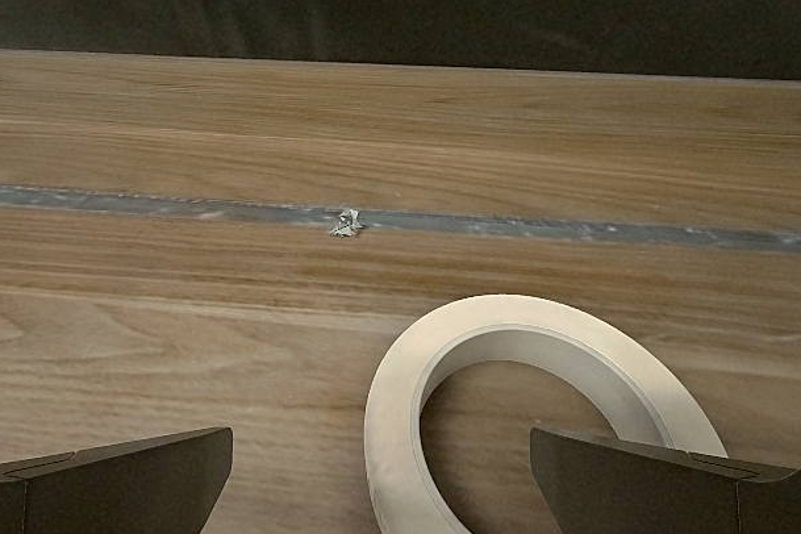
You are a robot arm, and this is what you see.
Quick one: is the spot at pixel (x=161, y=359) leftward of the tool tip? Return JSON.
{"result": true}
Quick one: is the spot at pixel (x=710, y=445) leftward of the tool tip? Return JSON.
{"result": false}
For alignment with the spot at pixel (x=161, y=359), how much vertical motion in the tool frame does the gripper need (centimetres)? Return JSON. Positive means up.
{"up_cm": 1.1}
Tell me how much farther the gripper must advance to line up with the spot at pixel (x=710, y=445). In centimetres, please. Return JSON.
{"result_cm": 3.3}
Is the gripper going to be short of the spot at pixel (x=161, y=359) even after moving 19 centimetres in the direction it points? Return JSON.
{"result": false}
